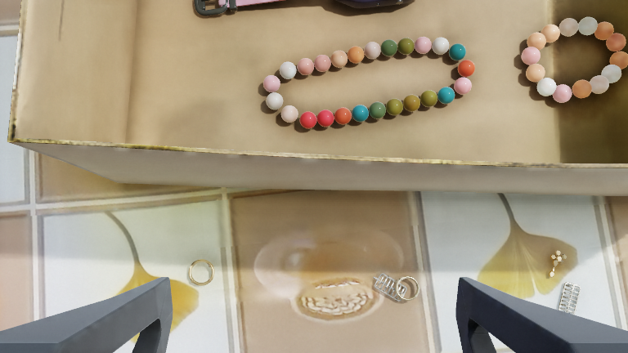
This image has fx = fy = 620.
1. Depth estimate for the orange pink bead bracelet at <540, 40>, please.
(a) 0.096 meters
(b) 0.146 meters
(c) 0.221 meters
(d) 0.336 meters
d
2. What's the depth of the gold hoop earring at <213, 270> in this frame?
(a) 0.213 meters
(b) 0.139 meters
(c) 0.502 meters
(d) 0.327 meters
d
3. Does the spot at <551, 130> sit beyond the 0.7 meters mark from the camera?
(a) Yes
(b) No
b
